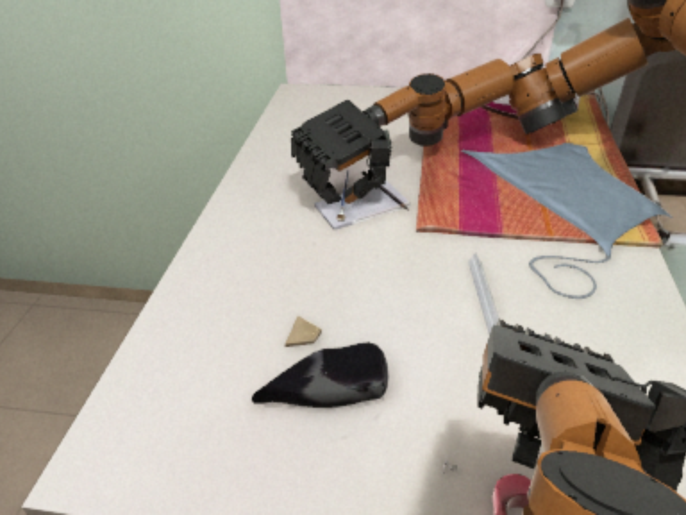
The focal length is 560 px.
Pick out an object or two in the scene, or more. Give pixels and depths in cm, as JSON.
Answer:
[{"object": "blue-grey cloth", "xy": [552, 170], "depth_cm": 123.6}, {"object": "striped woven mat", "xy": [501, 208], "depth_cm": 113.3}, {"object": "tan trapezoid block", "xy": [306, 335], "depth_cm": 87.2}, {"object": "white notebook", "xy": [384, 206], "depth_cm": 114.8}, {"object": "grey ruler", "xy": [490, 312], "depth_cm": 89.2}]

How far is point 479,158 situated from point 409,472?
80.5 cm

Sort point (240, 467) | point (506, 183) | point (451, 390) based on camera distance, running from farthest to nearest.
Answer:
point (506, 183) → point (451, 390) → point (240, 467)

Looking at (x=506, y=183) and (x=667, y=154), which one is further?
(x=667, y=154)

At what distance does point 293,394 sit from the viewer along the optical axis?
763 mm

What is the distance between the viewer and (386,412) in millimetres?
768

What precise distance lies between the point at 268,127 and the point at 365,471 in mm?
1005

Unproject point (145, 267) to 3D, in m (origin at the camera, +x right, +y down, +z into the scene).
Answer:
(-0.808, 0.040, 2.295)

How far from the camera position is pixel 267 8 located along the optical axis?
5.172 feet

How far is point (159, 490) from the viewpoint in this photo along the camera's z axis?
0.689 m

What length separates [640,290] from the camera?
3.094 ft

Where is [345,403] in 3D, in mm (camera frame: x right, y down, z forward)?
(4, 200, 768)

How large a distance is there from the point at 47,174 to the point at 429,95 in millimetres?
1566

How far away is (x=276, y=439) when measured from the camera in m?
0.741

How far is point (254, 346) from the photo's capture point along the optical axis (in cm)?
87.1

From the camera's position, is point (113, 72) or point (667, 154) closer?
point (113, 72)

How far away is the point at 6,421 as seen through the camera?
1974mm

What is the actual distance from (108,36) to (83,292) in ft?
3.896
